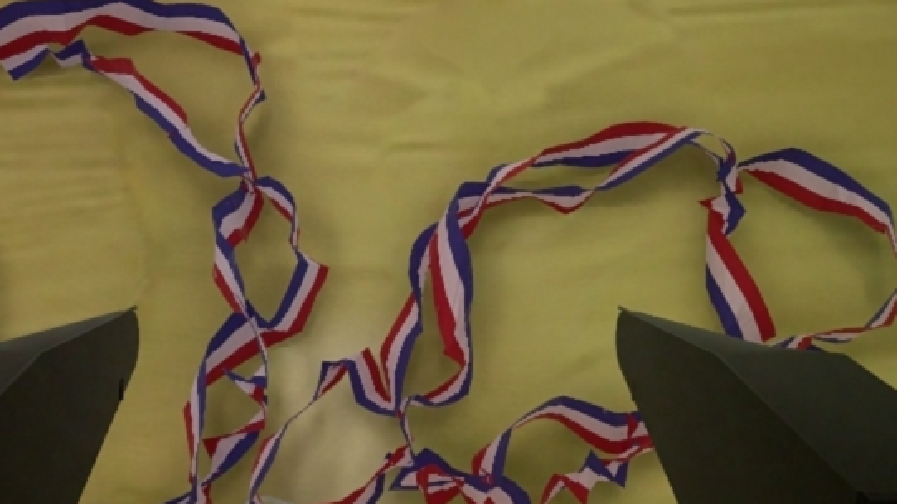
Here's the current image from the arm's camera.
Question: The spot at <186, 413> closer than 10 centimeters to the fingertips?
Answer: Yes

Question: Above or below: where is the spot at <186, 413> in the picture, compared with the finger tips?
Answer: In the picture, the spot at <186, 413> is below the finger tips.

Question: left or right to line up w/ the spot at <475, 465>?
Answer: Hmm, right.

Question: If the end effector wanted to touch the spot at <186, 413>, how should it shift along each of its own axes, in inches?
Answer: Move the gripper 1.4 inches left, 1.3 inches down and 1.6 inches forward.

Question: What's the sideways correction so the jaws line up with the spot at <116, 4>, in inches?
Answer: From here, 2.3 inches left.

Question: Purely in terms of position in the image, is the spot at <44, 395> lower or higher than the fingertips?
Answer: In the image, the spot at <44, 395> appears lower than the fingertips.

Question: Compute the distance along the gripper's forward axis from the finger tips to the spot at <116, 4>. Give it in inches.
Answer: Close to 3.8 inches.

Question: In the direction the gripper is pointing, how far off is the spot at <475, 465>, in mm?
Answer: Around 33 millimeters to go.

